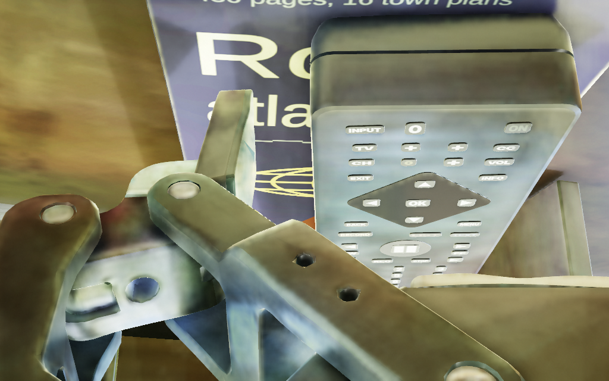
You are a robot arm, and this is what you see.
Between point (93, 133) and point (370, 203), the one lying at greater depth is point (93, 133).
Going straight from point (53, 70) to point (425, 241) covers 13.0 cm.
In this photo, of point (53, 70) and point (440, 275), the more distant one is point (53, 70).
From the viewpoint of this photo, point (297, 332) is 8.7 cm away.
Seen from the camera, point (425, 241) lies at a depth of 21.6 cm.
